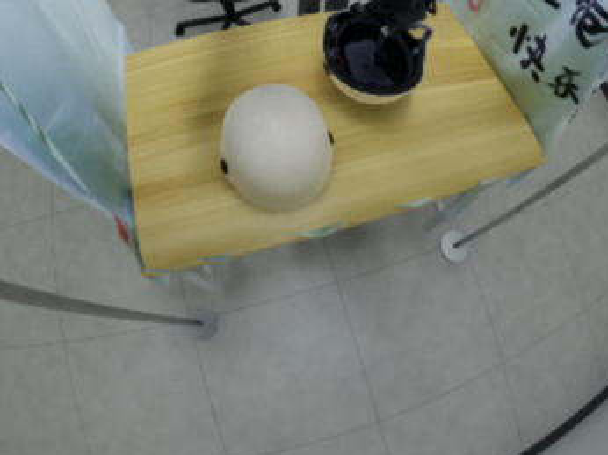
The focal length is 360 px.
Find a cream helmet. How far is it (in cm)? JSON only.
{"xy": [269, 130], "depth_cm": 61.1}
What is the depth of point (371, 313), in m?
1.315
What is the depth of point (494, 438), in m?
1.066
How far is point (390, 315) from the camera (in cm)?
131.0
